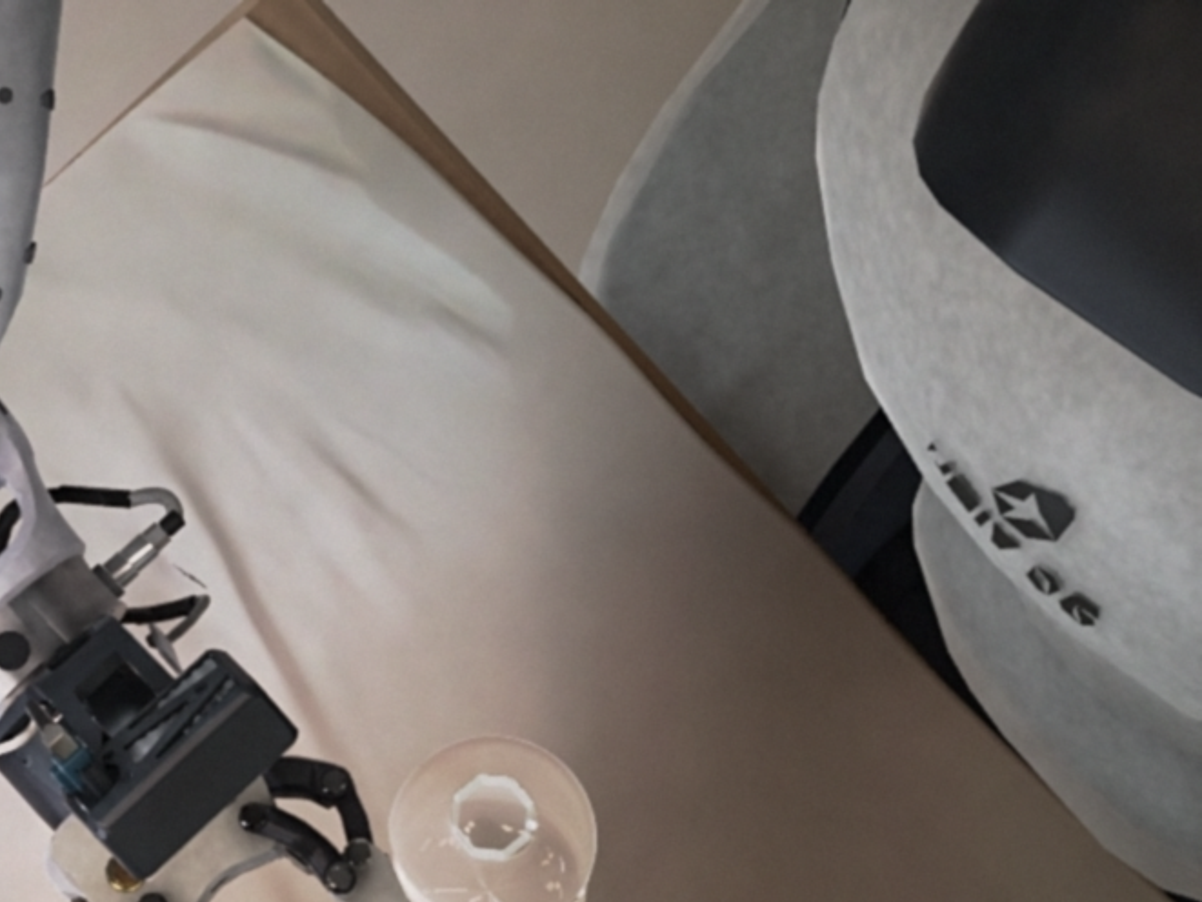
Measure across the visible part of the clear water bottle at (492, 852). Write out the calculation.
Real size ≈ 6.8 cm
Opposite edges: (393, 852), (596, 852)
Size in pixels = 596 - 393 = 203 px
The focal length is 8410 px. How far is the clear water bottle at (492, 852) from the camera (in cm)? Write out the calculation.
Depth = focal length * real size / size in pixels = 8410 * 6.8 / 203 = 281.7 cm
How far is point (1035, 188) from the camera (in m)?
2.008
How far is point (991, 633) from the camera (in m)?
2.707
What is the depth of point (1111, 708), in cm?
267.5
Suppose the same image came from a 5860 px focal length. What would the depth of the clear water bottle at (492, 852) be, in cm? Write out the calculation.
Depth = focal length * real size / size in pixels = 5860 * 6.8 / 203 = 196.3 cm
